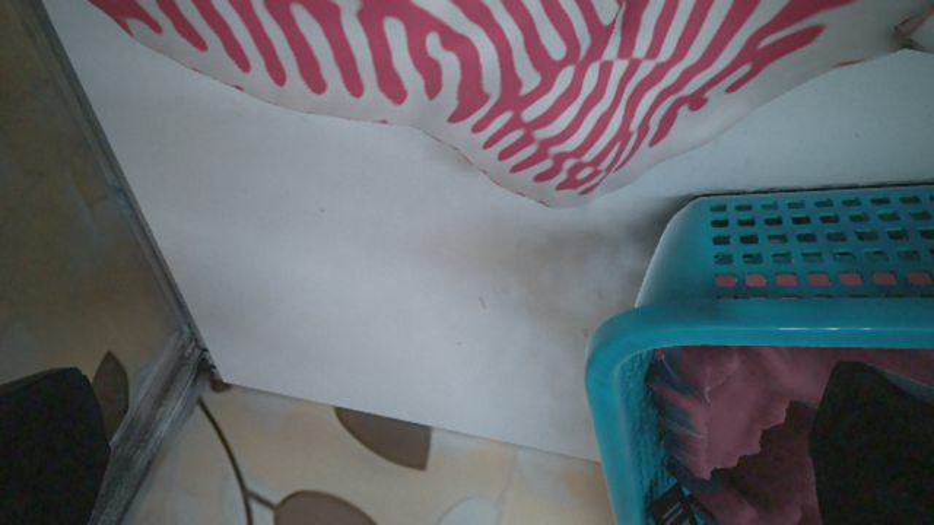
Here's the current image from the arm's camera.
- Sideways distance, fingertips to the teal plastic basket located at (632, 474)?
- right 8.5 centimeters
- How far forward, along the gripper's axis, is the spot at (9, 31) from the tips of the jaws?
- 32.3 centimeters
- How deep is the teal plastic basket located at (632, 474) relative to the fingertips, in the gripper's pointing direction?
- 17.3 centimeters
